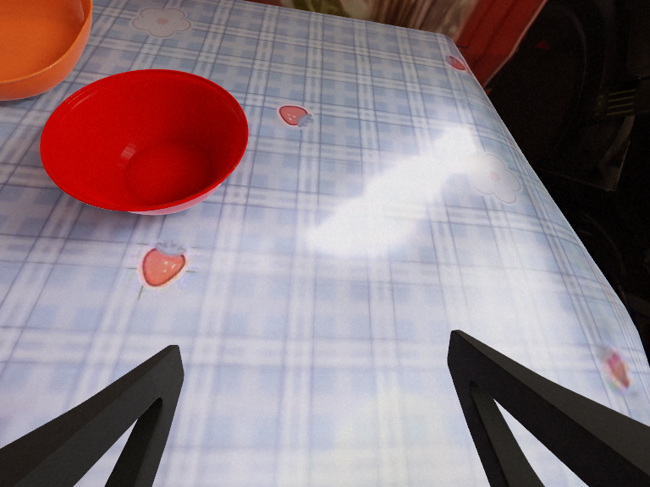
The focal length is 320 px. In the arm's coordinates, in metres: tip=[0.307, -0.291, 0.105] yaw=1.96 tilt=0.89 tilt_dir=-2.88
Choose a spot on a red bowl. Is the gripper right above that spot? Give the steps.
Red bowl: at (144, 145)
Where the gripper would land: (293, 371)
Error right in the image ~ -0.110 m
Error up in the image ~ 0.148 m
Image right, in the arm's axes = (cos(yaw), sin(yaw)) = (cos(1.96), sin(1.96)) = (-0.379, 0.925)
Image up, in the arm's axes = (-sin(yaw), cos(yaw)) = (-0.925, -0.379)
Move = error right * image right + error up * image up = -0.110 * (-0.379, 0.925) + 0.148 * (-0.925, -0.379) = (-0.095, -0.158) m
New position = tip + move = (0.307, -0.291) + (-0.095, -0.158) = (0.212, -0.449) m
Distance to move = sqrt((-0.095)**2 + (-0.158)**2) = 0.184 m
Lined up (within 0.02 m)? 0.184 >= 0.02, so no
